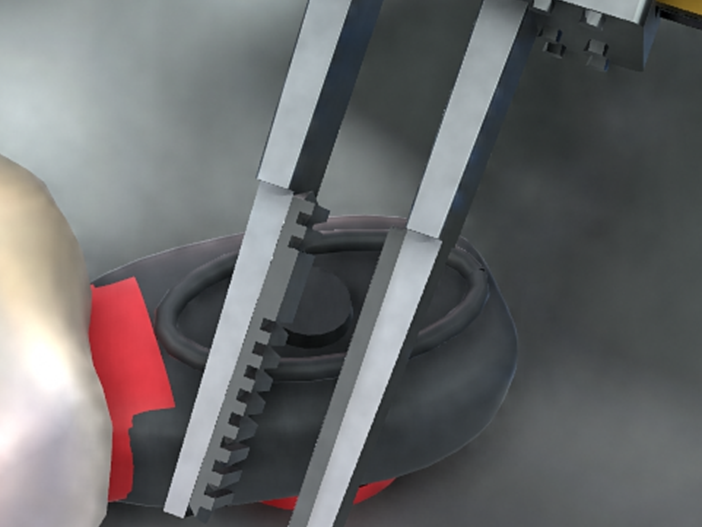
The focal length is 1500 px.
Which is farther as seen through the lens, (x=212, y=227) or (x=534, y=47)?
(x=534, y=47)

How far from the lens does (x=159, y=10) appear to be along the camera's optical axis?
1.171 feet

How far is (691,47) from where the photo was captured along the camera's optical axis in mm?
385

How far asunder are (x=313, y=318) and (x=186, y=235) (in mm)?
62

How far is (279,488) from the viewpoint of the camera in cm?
27.1

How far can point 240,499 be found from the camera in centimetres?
27.1

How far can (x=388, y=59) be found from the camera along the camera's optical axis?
0.366 m

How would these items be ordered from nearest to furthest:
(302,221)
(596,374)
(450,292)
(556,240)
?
(302,221) → (450,292) → (596,374) → (556,240)

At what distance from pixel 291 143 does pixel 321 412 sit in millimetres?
51

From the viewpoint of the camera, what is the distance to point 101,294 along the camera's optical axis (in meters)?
0.270

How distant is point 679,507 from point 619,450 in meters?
0.017

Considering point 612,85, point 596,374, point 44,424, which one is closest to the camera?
point 44,424

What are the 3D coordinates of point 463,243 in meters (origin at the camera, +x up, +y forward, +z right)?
(0.004, 0.293, 0.022)

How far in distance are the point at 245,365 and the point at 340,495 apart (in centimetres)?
2.6

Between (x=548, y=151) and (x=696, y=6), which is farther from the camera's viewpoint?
(x=548, y=151)

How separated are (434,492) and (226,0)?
136mm

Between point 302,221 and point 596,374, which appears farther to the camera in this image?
point 596,374

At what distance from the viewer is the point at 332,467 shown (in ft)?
0.779

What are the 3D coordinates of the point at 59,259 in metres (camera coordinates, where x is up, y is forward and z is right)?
(0.001, 0.238, -0.046)

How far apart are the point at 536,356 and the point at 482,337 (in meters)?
0.049

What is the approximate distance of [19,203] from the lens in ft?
0.767

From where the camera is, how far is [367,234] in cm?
28.3

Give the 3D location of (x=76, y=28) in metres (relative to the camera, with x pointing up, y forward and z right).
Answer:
(0.054, 0.349, -0.063)
